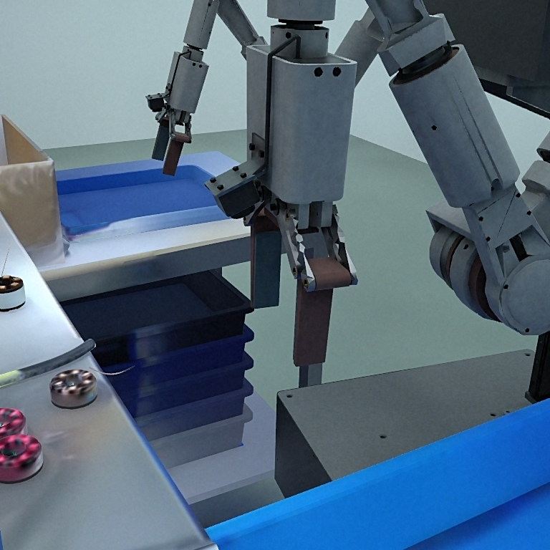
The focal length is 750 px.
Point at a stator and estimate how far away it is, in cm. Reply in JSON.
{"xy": [62, 387], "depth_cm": 57.7}
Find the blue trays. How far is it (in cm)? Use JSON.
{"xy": [153, 395], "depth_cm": 150.4}
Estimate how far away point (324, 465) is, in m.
1.203
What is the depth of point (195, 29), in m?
1.201
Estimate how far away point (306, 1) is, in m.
0.422
